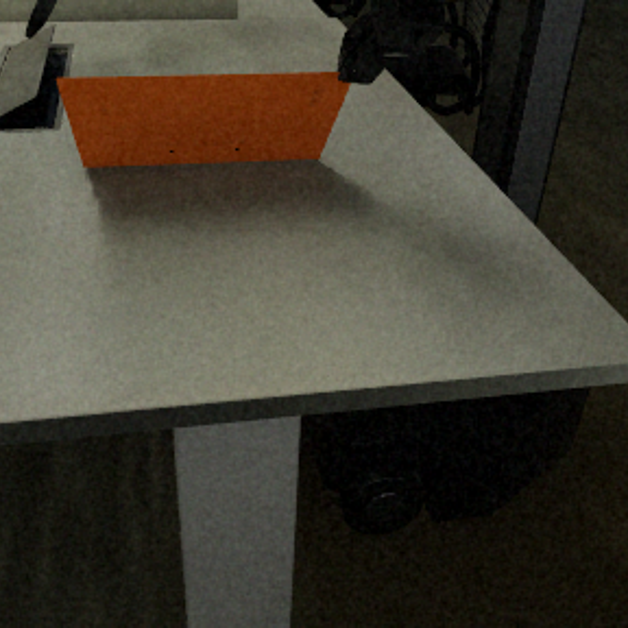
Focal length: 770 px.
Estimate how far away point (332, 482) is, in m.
1.66
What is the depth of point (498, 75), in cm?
139.5
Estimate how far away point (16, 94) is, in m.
1.26
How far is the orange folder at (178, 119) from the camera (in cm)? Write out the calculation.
Actual size ≈ 34.0 cm
Edges: (70, 122), (337, 116)
Size in the image = sqrt((337 - 70)^2 + (122 - 116)^2) = 267 px
Depth = focal length * actual size / size in the image = 770 * 34.0 / 267 = 98.1 cm
